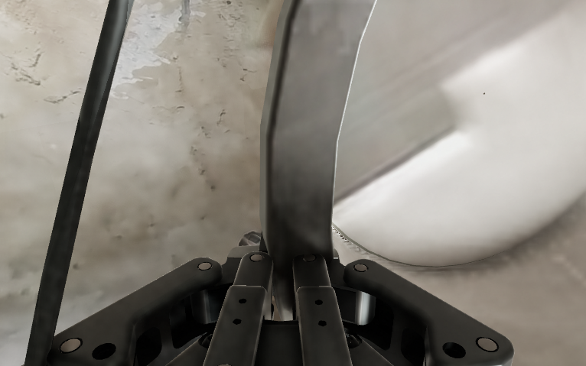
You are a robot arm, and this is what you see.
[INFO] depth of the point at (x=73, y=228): 11.1cm
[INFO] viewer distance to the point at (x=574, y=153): 43.0cm
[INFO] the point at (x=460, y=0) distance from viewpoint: 34.5cm
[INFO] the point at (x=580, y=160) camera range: 43.5cm
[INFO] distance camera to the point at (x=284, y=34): 12.9cm
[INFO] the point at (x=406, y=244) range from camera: 42.5cm
